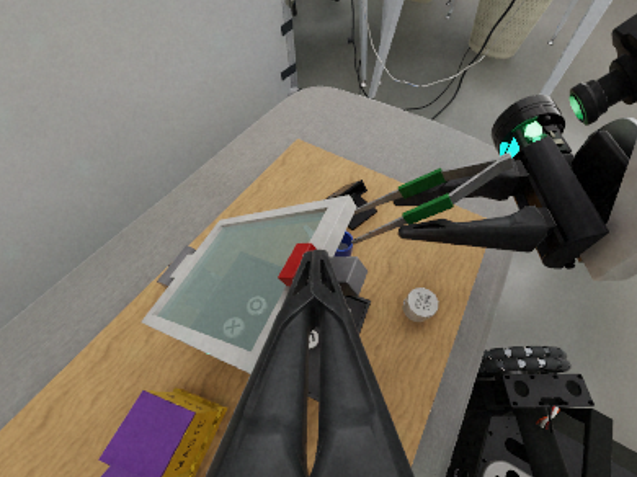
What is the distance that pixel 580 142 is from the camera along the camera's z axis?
1.045 metres

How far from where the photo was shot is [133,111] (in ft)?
1.720

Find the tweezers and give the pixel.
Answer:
(492, 167)

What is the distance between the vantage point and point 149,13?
485 millimetres

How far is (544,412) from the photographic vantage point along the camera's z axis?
15.93 inches

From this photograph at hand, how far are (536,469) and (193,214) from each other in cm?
69.5

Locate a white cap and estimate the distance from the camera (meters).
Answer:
(420, 301), 0.256 meters

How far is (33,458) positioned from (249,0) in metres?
0.777

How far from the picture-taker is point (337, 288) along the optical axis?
0.077m

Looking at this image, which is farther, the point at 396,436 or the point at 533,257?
the point at 533,257

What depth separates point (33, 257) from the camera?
0.496 meters

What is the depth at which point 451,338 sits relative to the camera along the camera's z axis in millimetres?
252

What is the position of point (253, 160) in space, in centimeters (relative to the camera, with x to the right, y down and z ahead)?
(-10.1, -12.1, 45.9)

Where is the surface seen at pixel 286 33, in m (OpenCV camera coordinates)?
(-0.066, -0.491, 0.711)

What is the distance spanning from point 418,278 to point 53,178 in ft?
1.956

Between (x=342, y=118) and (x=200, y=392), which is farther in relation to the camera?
(x=342, y=118)

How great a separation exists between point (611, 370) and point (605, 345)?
0.062 m

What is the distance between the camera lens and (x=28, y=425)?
22.8cm

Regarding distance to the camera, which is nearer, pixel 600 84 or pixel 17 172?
pixel 600 84
